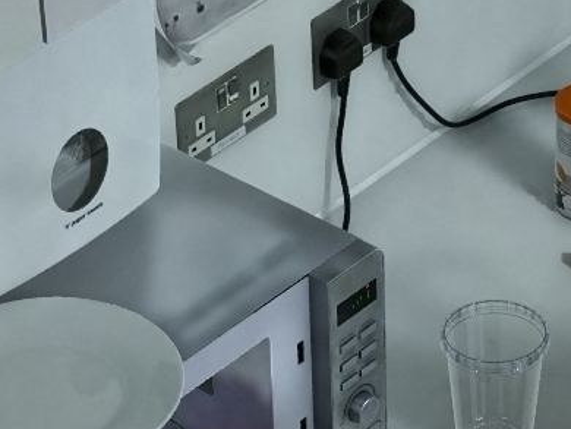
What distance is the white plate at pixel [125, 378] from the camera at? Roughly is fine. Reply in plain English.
Depth: 8ft.
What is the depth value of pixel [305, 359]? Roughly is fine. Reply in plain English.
Somewhere near 9ft.
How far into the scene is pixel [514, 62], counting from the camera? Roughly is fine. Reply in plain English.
Roughly 11ft.
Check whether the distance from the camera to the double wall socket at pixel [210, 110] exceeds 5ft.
yes
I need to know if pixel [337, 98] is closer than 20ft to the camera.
yes
